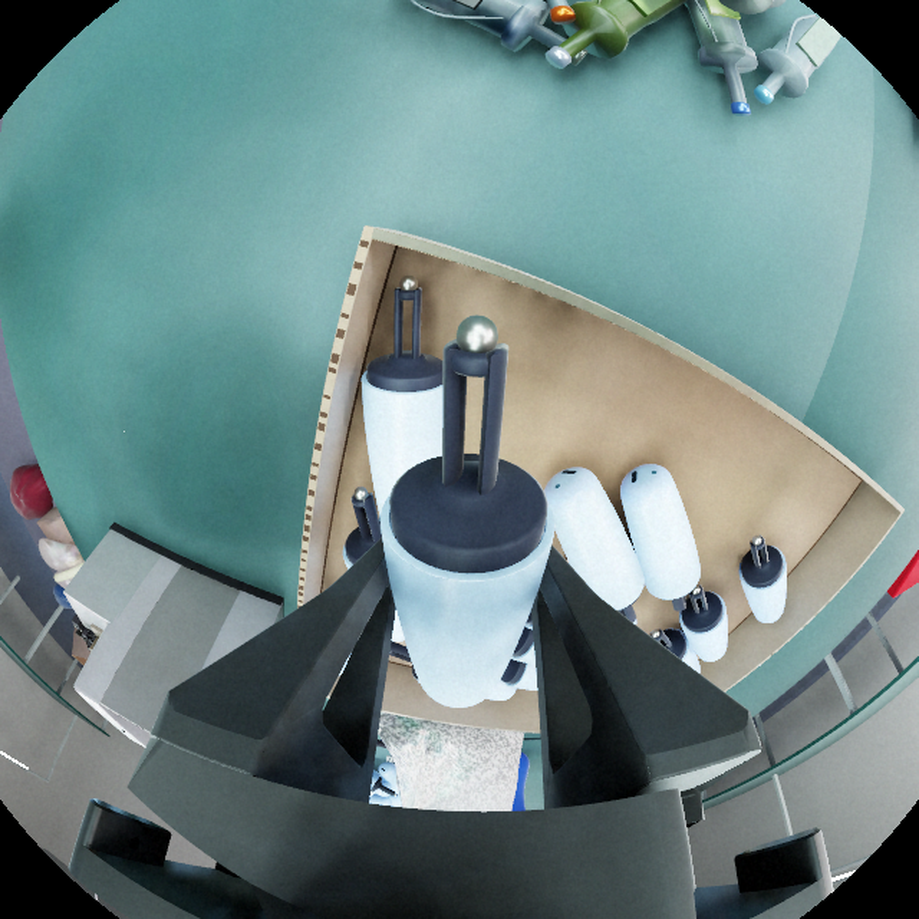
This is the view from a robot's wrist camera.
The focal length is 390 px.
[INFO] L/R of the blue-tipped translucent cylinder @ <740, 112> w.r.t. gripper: right
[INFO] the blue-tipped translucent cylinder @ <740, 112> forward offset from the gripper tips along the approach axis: 92 millimetres
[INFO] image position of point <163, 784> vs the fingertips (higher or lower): lower
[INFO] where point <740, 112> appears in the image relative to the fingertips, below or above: above
